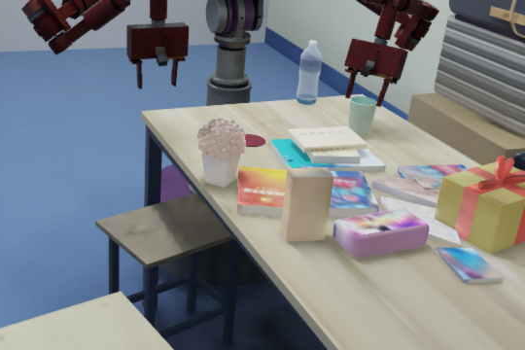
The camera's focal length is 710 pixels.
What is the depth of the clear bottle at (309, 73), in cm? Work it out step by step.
Actual size ≈ 18.9 cm
Edge pixels: (306, 104), (312, 46)
Apparent size = √((312 - 306)² + (104 - 46)²) = 58 px
Depth = focal length · actual size / apparent size = 710 · 18.9 / 58 = 231.4 cm
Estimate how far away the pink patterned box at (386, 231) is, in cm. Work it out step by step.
Actual size ≈ 20.1 cm
Edge pixels: (335, 240), (428, 224)
Apparent size = √((428 - 335)² + (240 - 224)²) = 94 px
Depth = focal length · actual size / apparent size = 710 · 20.1 / 94 = 151.8 cm
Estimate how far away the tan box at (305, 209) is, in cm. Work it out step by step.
Actual size ≈ 16.0 cm
Edge pixels: (302, 241), (310, 168)
Apparent size = √((310 - 302)² + (241 - 168)²) = 73 px
Depth = focal length · actual size / apparent size = 710 · 16.0 / 73 = 155.6 cm
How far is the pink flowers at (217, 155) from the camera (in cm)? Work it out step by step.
Actual size ≈ 17.0 cm
Edge pixels: (212, 184), (226, 117)
Apparent size = √((226 - 212)² + (184 - 117)²) = 68 px
Depth = focal length · actual size / apparent size = 710 · 17.0 / 68 = 177.5 cm
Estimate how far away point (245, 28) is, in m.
2.40
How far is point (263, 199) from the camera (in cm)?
164.7
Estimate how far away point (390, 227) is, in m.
1.50
